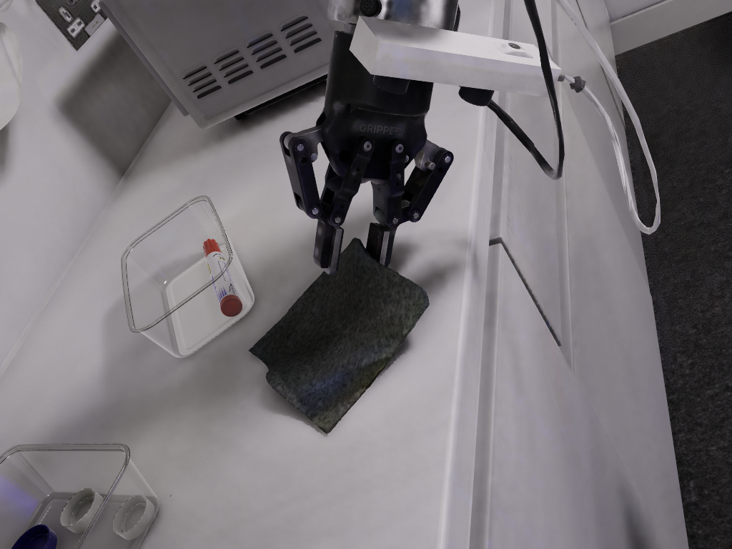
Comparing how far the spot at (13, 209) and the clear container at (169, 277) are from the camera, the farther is the spot at (13, 209).
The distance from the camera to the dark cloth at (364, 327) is 56 cm.
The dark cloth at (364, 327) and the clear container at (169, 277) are 32 cm apart.
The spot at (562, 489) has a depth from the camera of 64 cm.
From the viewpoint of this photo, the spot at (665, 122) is 205 cm away.
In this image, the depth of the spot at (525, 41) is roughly 103 cm.
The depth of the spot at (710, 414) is 139 cm.
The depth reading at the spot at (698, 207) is 177 cm.
